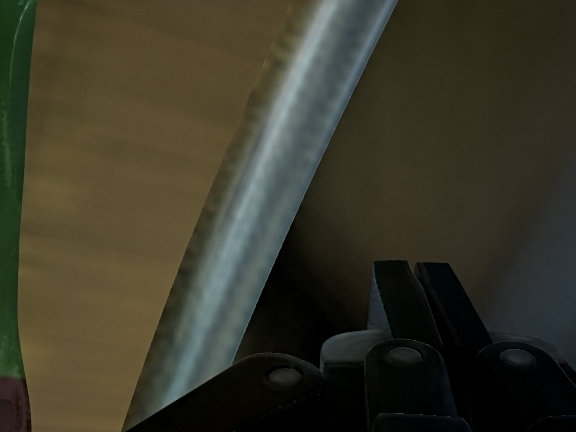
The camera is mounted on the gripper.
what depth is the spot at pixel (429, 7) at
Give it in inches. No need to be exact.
11 inches
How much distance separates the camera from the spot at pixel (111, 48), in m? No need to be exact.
0.94 metres
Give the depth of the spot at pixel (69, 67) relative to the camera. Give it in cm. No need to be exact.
93 centimetres
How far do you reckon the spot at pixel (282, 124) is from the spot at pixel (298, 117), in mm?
4 millimetres
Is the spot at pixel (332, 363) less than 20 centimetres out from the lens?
yes
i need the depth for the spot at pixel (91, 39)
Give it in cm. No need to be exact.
92 centimetres
